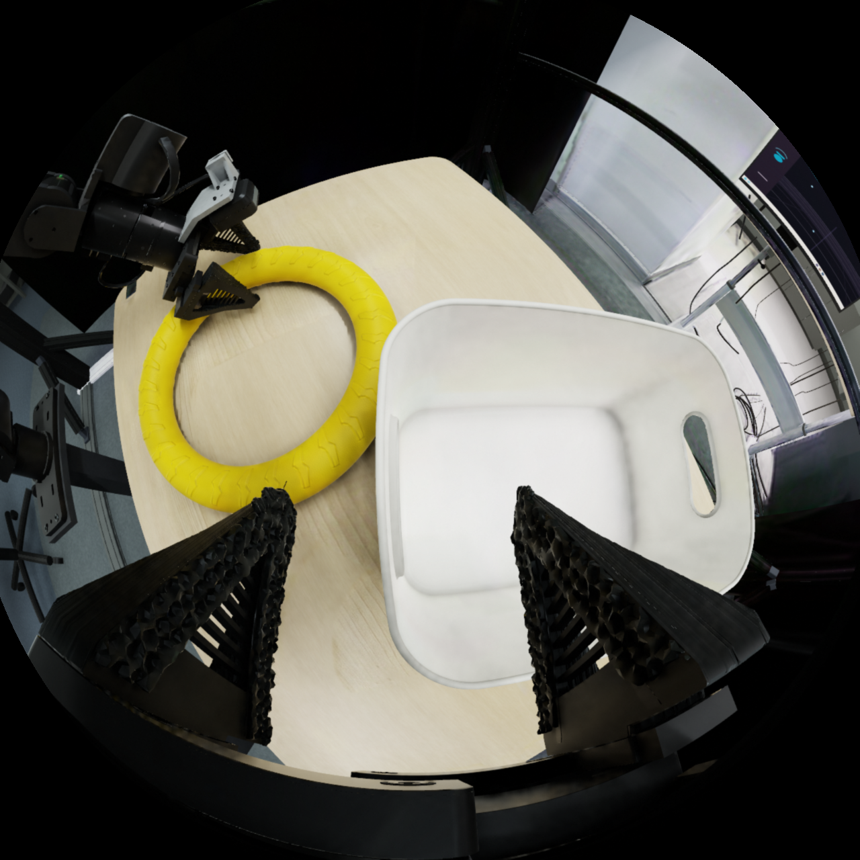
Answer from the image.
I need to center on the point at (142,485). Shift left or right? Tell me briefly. Left.
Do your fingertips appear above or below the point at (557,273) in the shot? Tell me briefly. In the shot, the fingertips are below the point at (557,273).
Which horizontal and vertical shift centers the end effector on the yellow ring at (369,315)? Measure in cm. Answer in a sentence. Move 3.6cm left and 2.3cm up to align with the yellow ring.
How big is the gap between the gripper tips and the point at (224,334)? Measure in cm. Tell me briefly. Something like 31.5cm.
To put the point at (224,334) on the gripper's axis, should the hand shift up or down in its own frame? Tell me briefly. Move up.
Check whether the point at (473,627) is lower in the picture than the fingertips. Yes.
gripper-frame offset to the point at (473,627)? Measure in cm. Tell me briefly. 3.6cm right, 12.0cm down and 1.1cm forward in the hand's frame.
